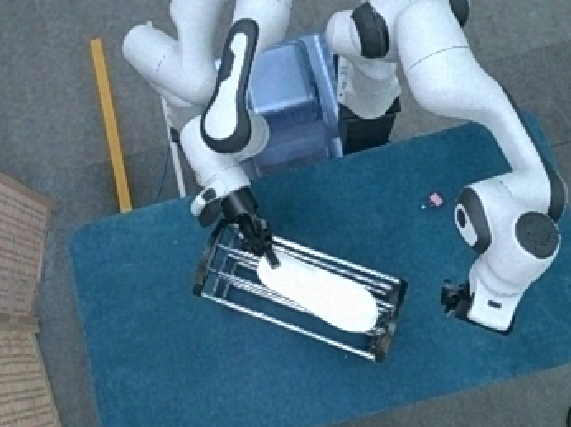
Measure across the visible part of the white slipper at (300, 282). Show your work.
Actual size ~ 27.4 cm
Endpoints: (260, 262), (375, 319)
Apparent size = sqrt((375 - 260)**2 + (319 - 262)**2) = 128 px
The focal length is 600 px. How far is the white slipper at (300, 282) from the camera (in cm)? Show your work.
Distance from the camera = focal length * actual size / apparent size = 600 * 27.4 / 128 = 128.4 cm
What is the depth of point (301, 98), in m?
1.74
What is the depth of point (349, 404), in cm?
159.3
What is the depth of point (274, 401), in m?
1.60
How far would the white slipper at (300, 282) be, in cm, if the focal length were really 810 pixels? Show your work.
Distance from the camera = focal length * actual size / apparent size = 810 * 27.4 / 128 = 173.4 cm
